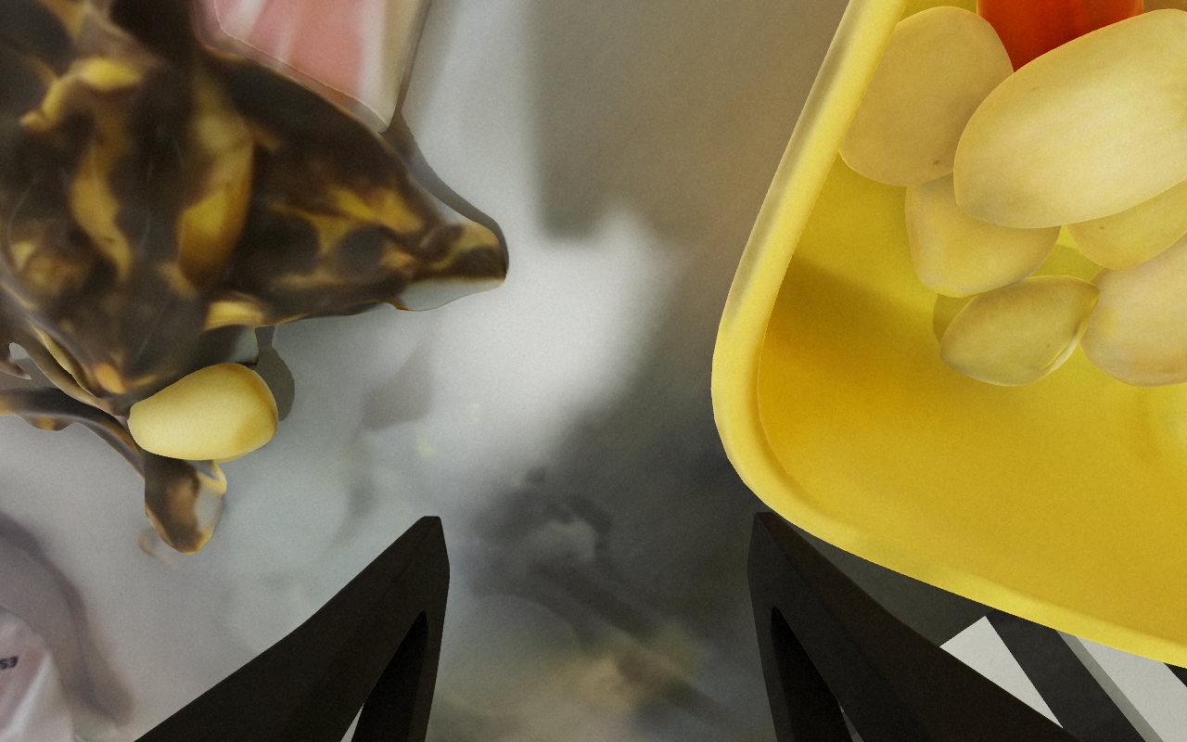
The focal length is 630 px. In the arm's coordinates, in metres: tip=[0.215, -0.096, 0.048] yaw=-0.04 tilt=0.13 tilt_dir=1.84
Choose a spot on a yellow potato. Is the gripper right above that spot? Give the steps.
Yellow potato: at (1038, 166)
Spot straight below the gripper: (608, 320)
Gap right in the image ≈ 0.090 m
Gap up in the image ≈ 0.056 m
Image right, in the arm's axes = (cos(yaw), sin(yaw)) = (cos(-0.04), sin(-0.04)) = (0.999, -0.040)
Image up, in the arm's axes = (-sin(yaw), cos(yaw)) = (0.040, 0.999)
Move = gap right · image right + gap up · image up = 0.090 · (0.999, -0.040) + 0.056 · (0.040, 0.999) = (0.092, 0.052) m
Goal = tip + move = (0.215, -0.096) + (0.092, 0.052) = (0.307, -0.044) m
Length of the move = √(0.092² + 0.052²) = 0.106 m
Lined up (within 0.02 m)? 0.106 ≥ 0.02, so no
